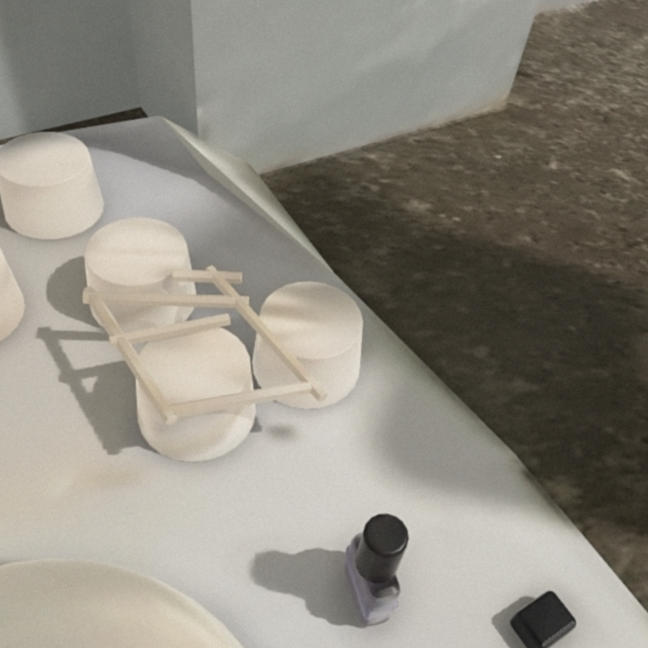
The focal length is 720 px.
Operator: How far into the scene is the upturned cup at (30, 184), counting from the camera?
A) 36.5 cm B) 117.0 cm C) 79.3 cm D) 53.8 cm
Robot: A) 36.5 cm
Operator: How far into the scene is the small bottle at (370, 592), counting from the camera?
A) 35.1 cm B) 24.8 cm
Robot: B) 24.8 cm
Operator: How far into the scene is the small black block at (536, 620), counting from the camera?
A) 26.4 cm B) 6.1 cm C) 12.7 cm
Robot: A) 26.4 cm
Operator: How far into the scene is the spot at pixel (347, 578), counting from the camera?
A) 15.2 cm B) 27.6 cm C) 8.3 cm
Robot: B) 27.6 cm
